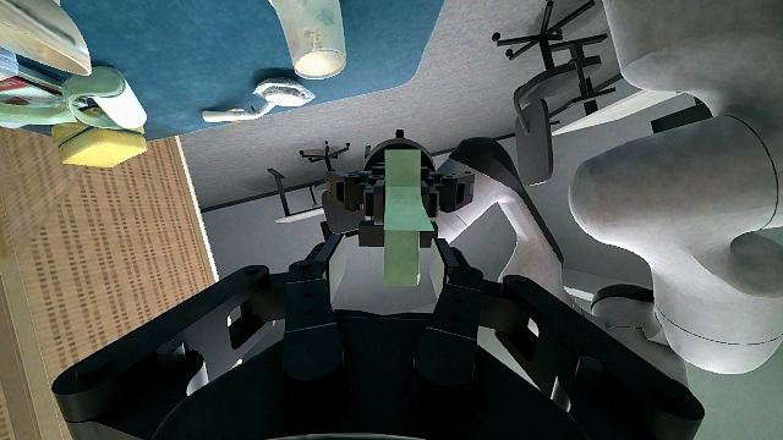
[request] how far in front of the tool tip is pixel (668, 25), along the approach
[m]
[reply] 0.133 m.
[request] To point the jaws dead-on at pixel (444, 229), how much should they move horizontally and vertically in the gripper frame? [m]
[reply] 0.074 m right and 0.063 m down.
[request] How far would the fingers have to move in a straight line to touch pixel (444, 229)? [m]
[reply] 0.250 m.
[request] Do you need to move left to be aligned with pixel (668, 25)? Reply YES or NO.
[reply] NO.
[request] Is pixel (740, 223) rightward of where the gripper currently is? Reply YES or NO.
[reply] YES.
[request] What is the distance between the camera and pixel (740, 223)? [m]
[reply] 0.231 m.
